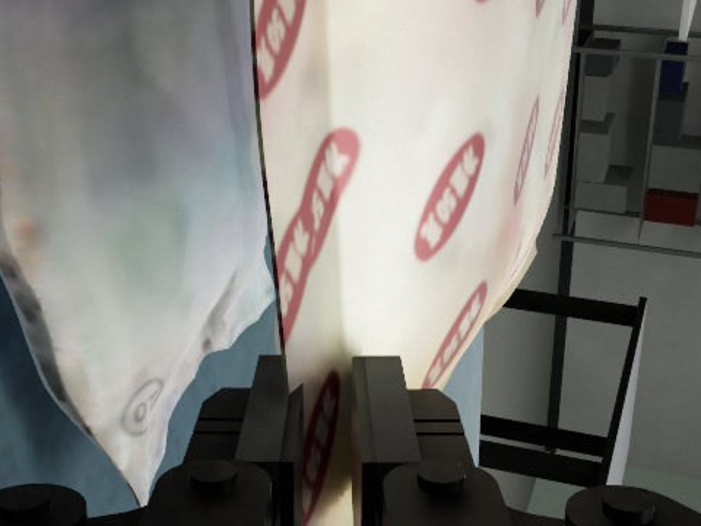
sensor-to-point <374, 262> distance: 0.16 m
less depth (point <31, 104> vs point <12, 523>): point <12, 523>
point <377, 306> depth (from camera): 0.16 m
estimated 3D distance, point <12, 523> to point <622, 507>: 0.06 m
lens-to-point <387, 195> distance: 0.16 m
